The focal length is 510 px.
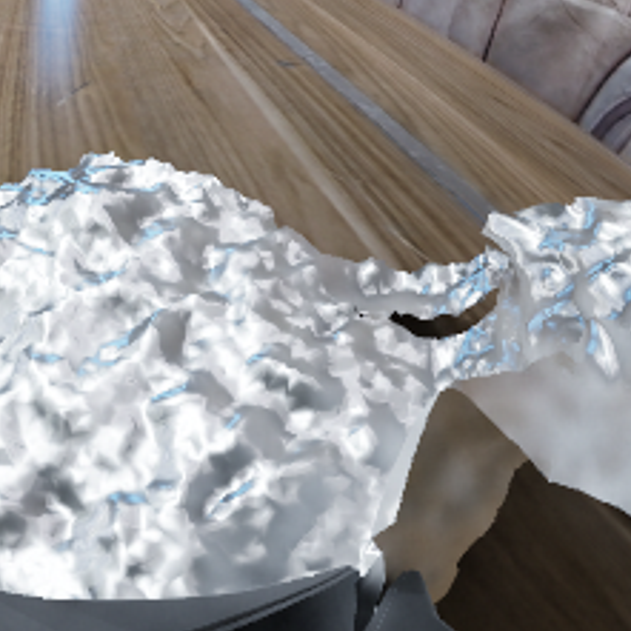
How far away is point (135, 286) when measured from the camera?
161 mm

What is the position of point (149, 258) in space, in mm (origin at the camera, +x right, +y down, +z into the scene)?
(-58, -17, 172)

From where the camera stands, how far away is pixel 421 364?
0.17m

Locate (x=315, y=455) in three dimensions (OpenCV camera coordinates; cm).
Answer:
(-0.1, 3.7, 13.5)

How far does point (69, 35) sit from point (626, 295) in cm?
40.5

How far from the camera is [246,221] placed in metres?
0.20

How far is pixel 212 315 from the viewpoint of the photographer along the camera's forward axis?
16.4cm

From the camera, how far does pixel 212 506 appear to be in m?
0.12

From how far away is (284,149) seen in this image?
276 millimetres

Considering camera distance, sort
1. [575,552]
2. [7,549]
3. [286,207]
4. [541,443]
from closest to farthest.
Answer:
[541,443]
[7,549]
[575,552]
[286,207]

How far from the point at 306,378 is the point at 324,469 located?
0.090 ft

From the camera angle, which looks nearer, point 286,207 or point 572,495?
point 572,495

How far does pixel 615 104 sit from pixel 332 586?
535 millimetres

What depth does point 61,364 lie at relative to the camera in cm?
13.6

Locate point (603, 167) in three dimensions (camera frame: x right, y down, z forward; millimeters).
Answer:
(249, -127, 383)

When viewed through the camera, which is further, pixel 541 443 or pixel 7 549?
pixel 7 549

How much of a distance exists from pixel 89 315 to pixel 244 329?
0.162 feet

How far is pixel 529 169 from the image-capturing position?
0.34m

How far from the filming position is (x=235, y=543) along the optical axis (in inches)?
4.65

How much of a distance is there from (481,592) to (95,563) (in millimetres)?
101

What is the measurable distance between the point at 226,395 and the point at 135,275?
52mm

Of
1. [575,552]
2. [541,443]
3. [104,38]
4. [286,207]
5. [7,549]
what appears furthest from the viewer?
[104,38]

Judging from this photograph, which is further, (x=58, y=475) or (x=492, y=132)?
(x=492, y=132)
